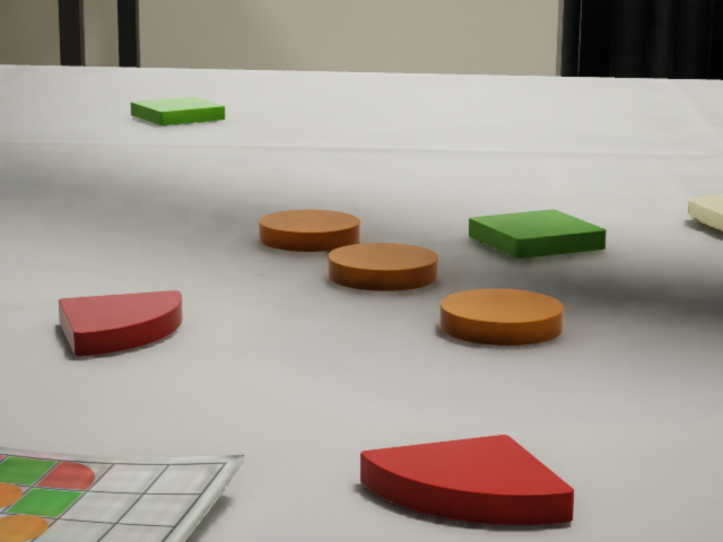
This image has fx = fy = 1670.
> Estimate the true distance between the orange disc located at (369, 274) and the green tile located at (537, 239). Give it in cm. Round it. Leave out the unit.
5
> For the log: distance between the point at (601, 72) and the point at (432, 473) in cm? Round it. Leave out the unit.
65
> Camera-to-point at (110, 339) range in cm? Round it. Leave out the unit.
33
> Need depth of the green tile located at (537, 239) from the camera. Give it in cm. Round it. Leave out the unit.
40
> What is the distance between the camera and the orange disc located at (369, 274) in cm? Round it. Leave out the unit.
37
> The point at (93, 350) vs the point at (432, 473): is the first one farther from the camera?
yes
